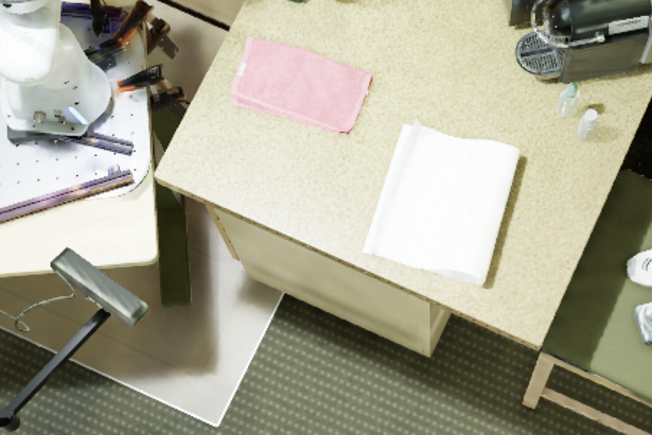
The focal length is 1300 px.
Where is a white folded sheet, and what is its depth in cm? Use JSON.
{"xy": [469, 178], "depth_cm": 257.0}
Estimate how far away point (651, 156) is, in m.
3.166
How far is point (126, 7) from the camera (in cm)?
277.9
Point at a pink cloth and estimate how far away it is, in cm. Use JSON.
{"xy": [287, 96], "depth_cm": 262.5}
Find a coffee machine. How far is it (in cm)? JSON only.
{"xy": [645, 15], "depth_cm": 245.4}
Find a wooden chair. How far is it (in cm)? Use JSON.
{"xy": [596, 318], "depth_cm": 274.5}
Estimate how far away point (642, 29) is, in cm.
250.2
